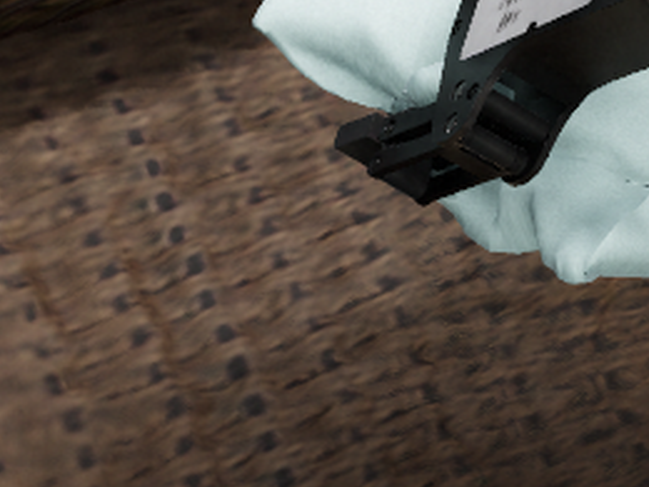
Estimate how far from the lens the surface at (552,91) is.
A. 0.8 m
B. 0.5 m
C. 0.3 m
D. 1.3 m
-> D
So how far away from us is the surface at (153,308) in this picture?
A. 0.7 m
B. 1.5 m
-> B
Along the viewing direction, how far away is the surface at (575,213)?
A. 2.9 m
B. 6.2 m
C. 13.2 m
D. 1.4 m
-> D
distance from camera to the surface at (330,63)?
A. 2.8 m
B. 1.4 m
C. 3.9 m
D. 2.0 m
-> B
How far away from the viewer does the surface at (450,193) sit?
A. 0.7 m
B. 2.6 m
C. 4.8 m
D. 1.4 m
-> D
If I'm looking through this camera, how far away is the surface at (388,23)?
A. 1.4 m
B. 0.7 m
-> A
